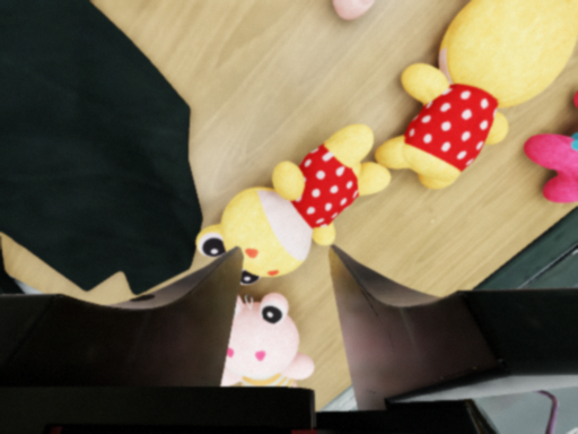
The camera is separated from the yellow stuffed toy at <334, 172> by 9.2 in.
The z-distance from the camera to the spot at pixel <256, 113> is 10.4 in.
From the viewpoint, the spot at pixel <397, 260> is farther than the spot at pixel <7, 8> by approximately 5.4 in.
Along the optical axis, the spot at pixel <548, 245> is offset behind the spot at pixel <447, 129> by 5.4 in.
